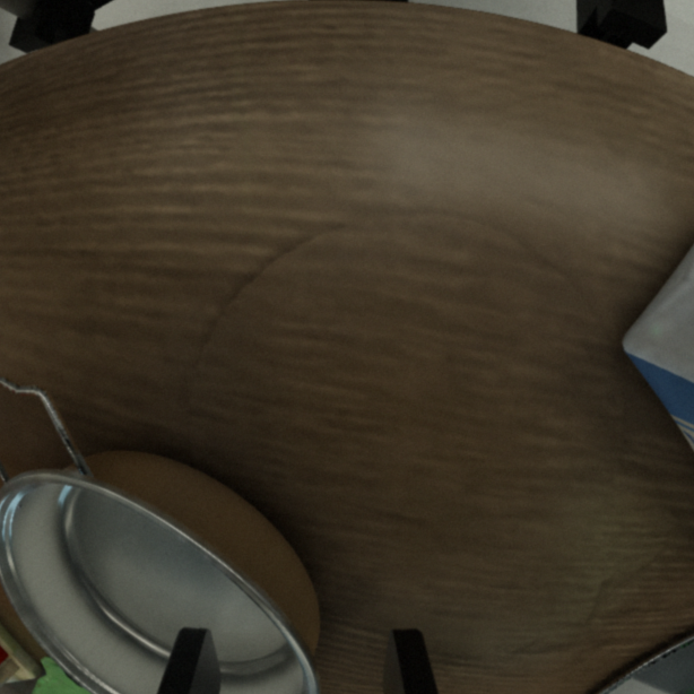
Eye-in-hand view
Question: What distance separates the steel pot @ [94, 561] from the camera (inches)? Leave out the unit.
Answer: 4.4

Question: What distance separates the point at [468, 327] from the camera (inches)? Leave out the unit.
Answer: 3.3

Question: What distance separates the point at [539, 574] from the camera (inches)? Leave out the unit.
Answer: 3.6

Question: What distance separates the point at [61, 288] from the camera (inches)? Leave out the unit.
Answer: 3.8

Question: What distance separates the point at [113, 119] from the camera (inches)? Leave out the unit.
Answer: 3.4

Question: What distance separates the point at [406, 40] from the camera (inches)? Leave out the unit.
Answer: 3.0

